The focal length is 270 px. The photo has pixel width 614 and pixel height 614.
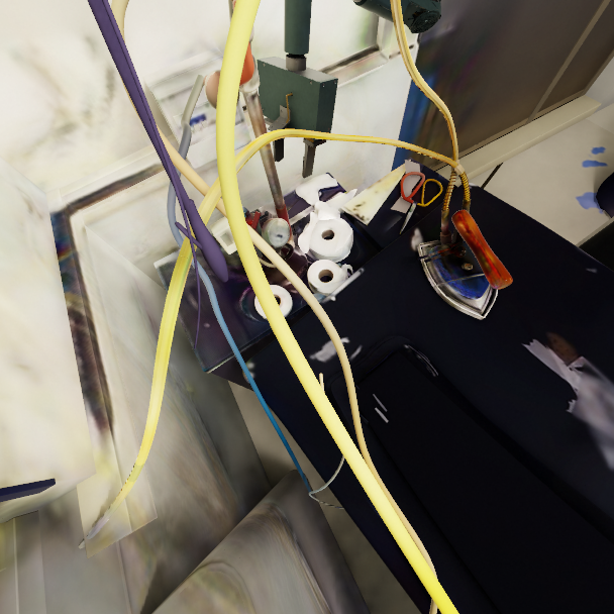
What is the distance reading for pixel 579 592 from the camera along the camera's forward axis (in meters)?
0.39

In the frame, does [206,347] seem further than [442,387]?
Yes

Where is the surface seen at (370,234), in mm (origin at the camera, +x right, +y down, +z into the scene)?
(161, -190, 716)

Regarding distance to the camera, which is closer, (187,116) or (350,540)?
(187,116)

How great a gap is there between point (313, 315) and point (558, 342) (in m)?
0.49

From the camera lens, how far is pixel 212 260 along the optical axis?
193 mm

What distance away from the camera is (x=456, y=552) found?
0.42m

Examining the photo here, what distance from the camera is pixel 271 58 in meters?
0.47

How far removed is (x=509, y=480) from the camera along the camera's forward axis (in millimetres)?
449

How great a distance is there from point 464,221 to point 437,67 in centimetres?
95.1

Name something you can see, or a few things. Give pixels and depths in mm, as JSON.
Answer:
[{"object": "large white roll", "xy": [338, 243], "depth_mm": 705}, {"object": "steam iron", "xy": [477, 288], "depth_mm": 571}, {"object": "cream strip", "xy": [386, 185], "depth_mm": 773}, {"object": "yellow hoses", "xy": [152, 411], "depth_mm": 239}]

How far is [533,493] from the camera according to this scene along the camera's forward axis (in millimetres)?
441

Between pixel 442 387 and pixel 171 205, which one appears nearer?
pixel 171 205

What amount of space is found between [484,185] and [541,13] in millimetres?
726

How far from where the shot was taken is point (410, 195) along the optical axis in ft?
2.44

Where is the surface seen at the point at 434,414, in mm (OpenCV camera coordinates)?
(224, 191, 495)

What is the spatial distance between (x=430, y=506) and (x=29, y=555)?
1.906 feet

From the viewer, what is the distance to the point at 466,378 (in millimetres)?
544
